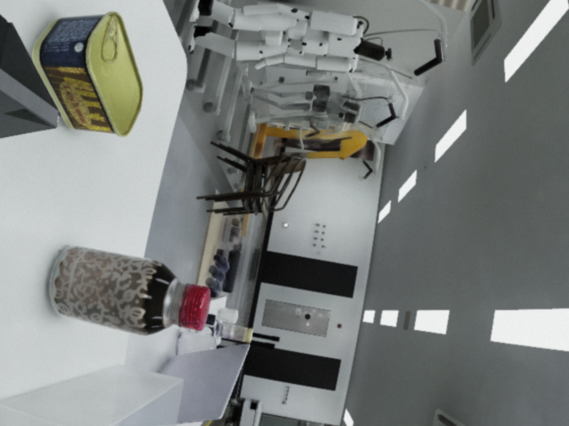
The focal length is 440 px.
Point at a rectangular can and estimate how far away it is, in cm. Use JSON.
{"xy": [86, 66], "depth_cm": 25.4}
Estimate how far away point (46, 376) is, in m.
0.36
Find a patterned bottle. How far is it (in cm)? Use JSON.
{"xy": [103, 300], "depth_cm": 33.4}
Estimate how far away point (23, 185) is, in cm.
28.6
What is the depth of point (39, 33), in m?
0.26
